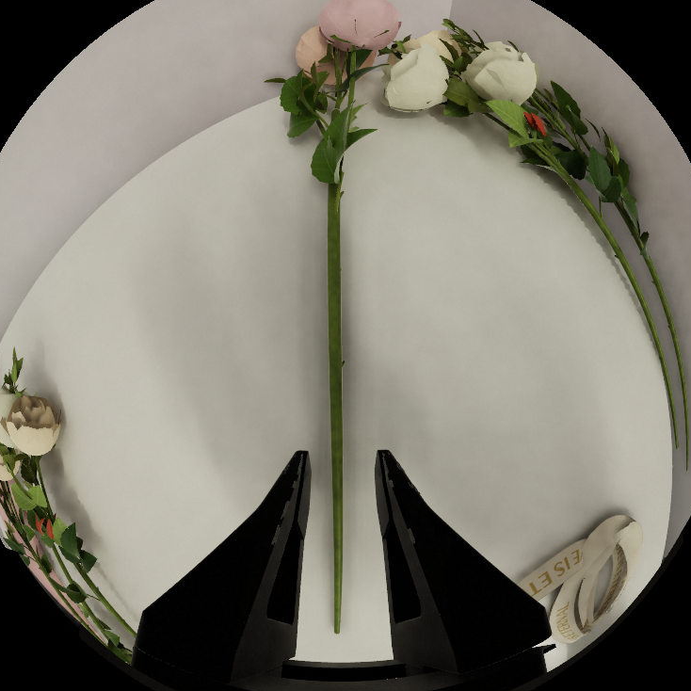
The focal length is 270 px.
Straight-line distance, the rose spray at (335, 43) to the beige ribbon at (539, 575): 39.6 cm.
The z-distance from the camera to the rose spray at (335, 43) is 10.9 cm.
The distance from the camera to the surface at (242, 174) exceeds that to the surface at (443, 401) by 2.7 cm.
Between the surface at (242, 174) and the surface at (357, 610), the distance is 30.2 cm.
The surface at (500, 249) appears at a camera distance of 13.9 cm.
